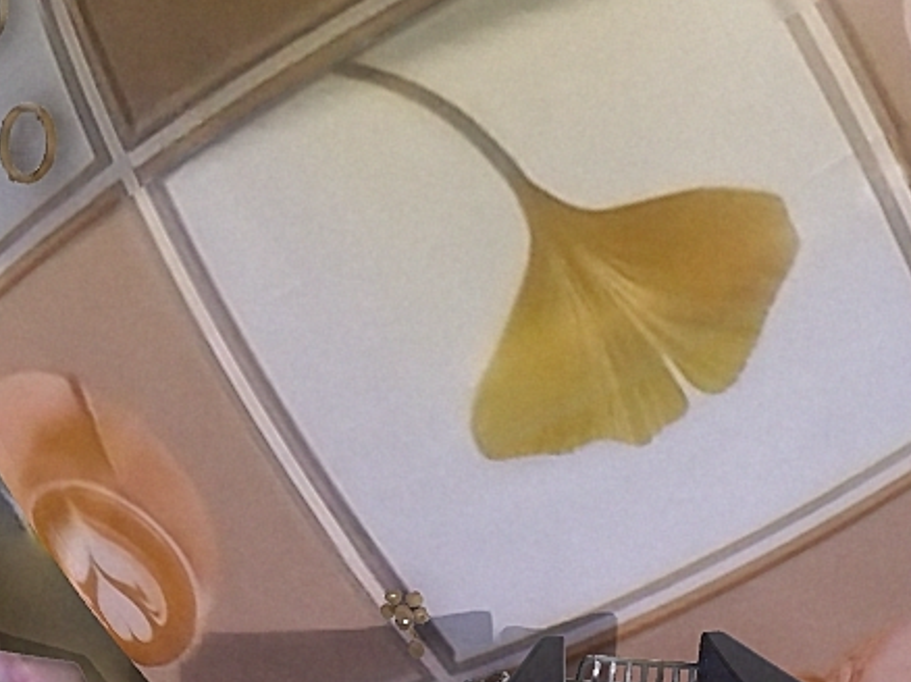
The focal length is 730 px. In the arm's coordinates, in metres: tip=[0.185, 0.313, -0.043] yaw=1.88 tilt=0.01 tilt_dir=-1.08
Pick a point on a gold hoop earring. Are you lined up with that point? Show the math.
Gold hoop earring: pixel (44, 119)
Where the gripper would land: (620, 572)
Gap right in the picture ≈ -0.096 m
Gap up in the picture ≈ 0.075 m
Picture right, in the arm's axes = (cos(yaw), sin(yaw)) = (cos(1.88), sin(1.88)) = (-0.304, 0.953)
Picture up, in the arm's axes = (-sin(yaw), cos(yaw)) = (-0.953, -0.304)
Move = gap right × picture right + gap up × picture up = -0.096 × (-0.304, 0.953) + 0.075 × (-0.953, -0.304) = (-0.042, -0.114) m
Goal = tip + move = (0.185, 0.313) + (-0.042, -0.114) = (0.143, 0.199) m
Length of the move = √((-0.042)² + (-0.114)²) = 0.121 m
Lined up (within 0.02 m)? 0.121 ≥ 0.02, so no
